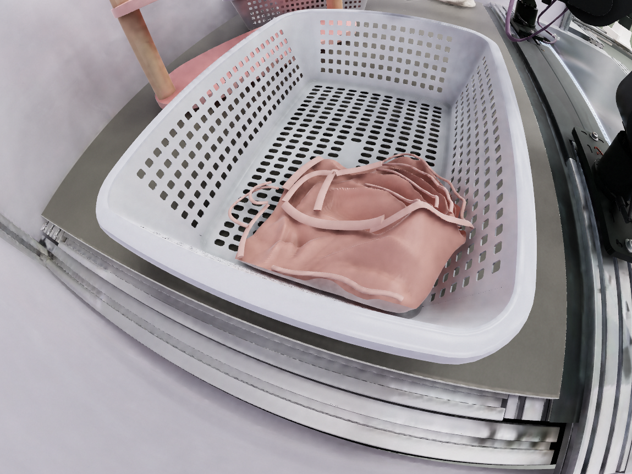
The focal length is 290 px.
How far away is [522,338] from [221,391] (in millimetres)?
280

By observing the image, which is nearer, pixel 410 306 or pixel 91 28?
pixel 410 306

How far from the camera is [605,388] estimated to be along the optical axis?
0.13 metres

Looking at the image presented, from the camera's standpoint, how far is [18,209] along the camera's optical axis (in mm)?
274

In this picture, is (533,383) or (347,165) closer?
(533,383)

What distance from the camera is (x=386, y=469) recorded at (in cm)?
14.8

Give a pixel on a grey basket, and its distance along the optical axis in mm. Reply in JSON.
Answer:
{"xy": [440, 331], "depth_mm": 96}

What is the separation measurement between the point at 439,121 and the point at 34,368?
0.40 m

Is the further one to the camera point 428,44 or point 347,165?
point 428,44

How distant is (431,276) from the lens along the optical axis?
140 millimetres

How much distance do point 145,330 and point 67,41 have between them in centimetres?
47.6

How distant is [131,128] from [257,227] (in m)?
0.33

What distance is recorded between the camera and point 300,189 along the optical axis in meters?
0.26

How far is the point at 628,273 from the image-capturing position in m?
0.18

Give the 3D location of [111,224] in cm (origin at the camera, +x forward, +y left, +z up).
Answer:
(14.0, 12.3, 0.8)

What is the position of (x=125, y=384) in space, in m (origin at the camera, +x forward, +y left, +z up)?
(0.126, 0.112, -0.086)

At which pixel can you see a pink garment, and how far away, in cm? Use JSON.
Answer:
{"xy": [377, 238], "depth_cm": 15.3}

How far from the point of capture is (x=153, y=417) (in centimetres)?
10.3

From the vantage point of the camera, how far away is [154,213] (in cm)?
19.6
